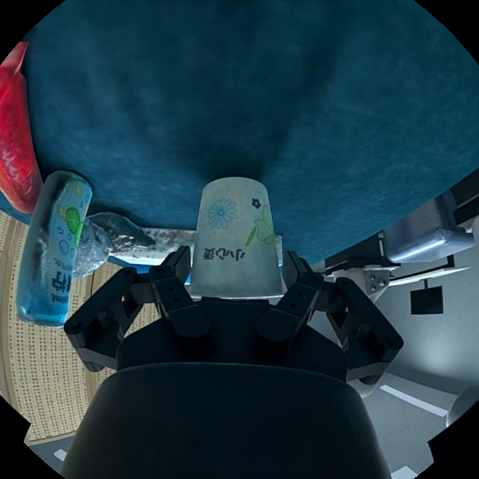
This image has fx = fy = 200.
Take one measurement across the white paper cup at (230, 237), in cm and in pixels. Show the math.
Actual span: about 5.5 cm
Edges: (195, 238), (274, 237)
Span in pixels = sqrt((274 - 195)^2 + (238 - 237)^2) = 79 px
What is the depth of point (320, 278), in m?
0.107
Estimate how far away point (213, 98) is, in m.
0.092
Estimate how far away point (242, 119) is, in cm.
10.7
